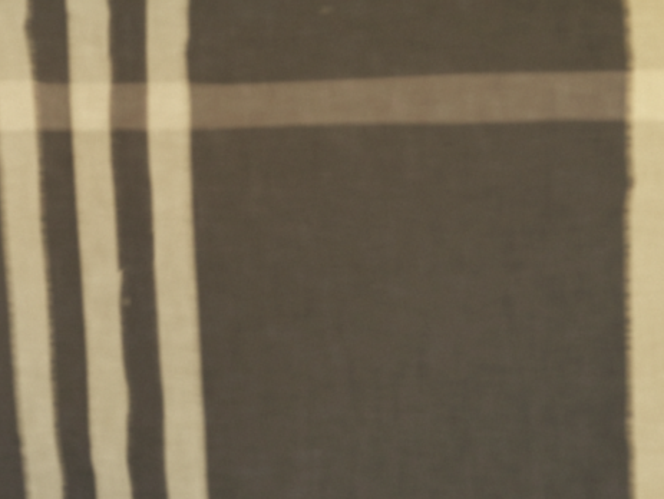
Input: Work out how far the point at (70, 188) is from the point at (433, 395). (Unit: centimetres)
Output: 6.0 cm.
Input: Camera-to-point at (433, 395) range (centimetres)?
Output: 11.7 cm.
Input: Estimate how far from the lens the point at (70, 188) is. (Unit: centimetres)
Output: 12.0 cm.
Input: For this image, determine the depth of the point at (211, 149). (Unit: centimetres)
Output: 11.7 cm.
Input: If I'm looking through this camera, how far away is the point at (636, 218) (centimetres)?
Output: 11.5 cm.
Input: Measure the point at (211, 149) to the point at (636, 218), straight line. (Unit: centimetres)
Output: 6.0 cm.
